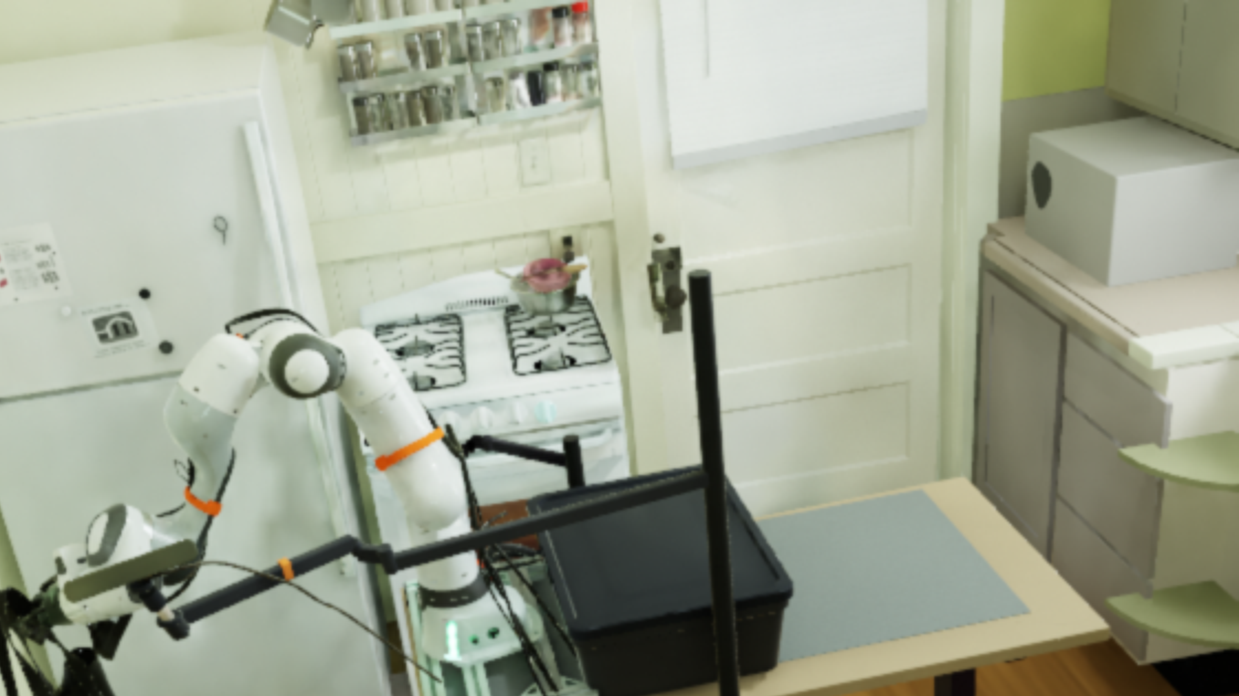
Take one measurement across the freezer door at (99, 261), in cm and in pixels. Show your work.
Actual size: about 52.8 cm
Edge pixels: (77, 112), (118, 379)
Size in the image = sqrt((118 - 77)^2 + (379 - 112)^2) = 270 px
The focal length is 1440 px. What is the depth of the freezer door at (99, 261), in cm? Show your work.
Distance = focal length * actual size / size in the image = 1440 * 52.8 / 270 = 281.6 cm
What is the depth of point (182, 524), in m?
2.368
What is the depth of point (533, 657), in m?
2.510
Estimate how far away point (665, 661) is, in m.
2.447
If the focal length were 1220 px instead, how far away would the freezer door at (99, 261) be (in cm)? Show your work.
Distance = focal length * actual size / size in the image = 1220 * 52.8 / 270 = 238.6 cm
